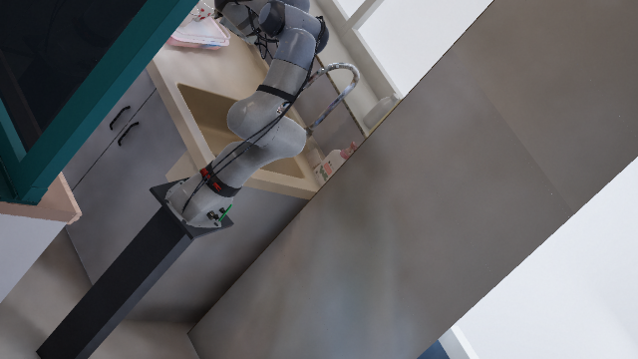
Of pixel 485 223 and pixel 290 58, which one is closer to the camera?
pixel 290 58

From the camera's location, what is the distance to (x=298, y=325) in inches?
172.30

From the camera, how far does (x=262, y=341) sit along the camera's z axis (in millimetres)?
4470

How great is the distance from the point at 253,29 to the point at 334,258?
32.30 inches

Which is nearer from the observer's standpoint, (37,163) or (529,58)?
(37,163)

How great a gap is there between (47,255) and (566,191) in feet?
5.919

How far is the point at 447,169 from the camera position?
13.329 feet

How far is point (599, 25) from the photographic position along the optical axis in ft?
12.403

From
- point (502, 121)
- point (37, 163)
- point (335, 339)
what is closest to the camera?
point (37, 163)

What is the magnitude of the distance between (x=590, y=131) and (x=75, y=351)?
5.555 feet

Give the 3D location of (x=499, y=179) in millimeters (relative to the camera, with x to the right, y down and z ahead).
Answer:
(544, -2, 3937)

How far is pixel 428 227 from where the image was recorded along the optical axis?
4.085 m

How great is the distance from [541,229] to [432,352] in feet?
1.771

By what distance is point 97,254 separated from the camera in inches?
173.97

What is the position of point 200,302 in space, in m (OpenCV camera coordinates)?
(-0.423, 0.441, 4.688)

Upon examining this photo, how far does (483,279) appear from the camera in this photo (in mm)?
3934

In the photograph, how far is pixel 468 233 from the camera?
3.989m
